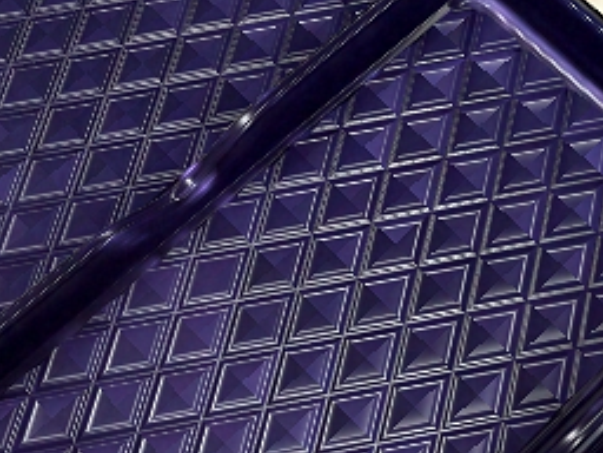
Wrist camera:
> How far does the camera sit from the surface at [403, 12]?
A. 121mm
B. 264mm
B
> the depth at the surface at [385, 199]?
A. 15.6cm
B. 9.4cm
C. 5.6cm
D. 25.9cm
D
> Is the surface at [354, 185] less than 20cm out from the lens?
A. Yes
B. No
B
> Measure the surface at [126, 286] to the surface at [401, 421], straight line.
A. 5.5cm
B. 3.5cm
A
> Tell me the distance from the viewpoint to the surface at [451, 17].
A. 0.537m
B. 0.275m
B
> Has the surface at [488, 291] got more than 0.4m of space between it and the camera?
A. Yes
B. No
B
